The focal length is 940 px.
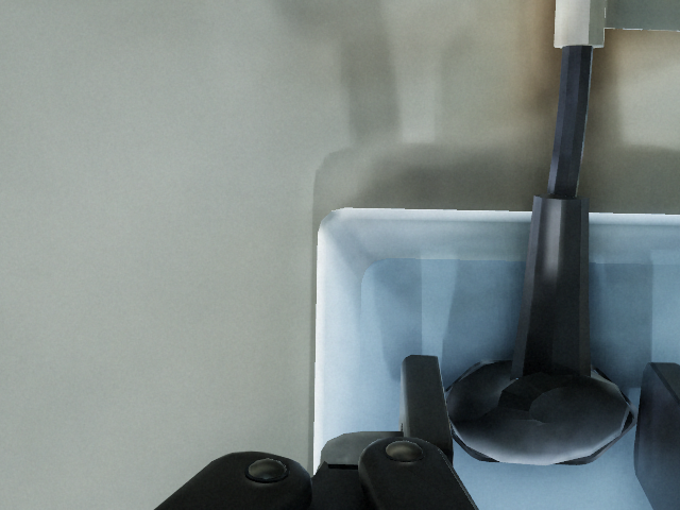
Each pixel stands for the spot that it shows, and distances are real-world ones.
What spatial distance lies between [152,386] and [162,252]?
0.028m

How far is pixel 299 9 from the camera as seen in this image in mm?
189

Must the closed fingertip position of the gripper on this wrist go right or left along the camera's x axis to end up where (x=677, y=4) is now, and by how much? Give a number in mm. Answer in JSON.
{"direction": "right", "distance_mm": 20}

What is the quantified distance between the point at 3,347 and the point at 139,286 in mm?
32

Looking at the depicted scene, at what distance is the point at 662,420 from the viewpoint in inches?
6.09

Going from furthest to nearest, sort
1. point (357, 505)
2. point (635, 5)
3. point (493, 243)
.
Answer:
point (493, 243)
point (635, 5)
point (357, 505)

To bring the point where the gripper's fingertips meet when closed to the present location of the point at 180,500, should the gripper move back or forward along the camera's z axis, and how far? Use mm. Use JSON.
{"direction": "back", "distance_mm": 58}

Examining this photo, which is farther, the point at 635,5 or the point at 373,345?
the point at 373,345

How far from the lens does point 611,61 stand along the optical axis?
18.6 centimetres

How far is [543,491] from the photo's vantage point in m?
0.179

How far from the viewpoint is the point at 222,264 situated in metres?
0.193

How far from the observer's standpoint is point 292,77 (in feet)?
0.622

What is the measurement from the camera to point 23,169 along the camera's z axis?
19.4cm

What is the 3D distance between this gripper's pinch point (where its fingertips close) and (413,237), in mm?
38

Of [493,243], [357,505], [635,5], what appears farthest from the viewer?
[493,243]

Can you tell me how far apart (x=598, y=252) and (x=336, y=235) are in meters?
0.050

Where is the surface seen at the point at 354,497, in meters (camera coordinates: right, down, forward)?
(0.002, 0.032, 0.124)

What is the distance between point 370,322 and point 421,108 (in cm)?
4.4

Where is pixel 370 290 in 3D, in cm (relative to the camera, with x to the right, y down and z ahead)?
(0.6, 0.7, 17.8)

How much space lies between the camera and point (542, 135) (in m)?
0.188

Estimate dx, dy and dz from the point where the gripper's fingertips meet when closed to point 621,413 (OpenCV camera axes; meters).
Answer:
(0.013, 0.000, -0.008)

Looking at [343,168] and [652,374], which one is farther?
[343,168]

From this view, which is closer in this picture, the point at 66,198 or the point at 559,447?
the point at 559,447

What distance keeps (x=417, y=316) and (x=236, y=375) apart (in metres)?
0.041

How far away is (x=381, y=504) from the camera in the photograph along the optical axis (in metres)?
0.113

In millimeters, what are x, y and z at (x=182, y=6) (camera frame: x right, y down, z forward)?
(-32, -50, 190)

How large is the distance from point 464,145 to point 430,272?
29 millimetres
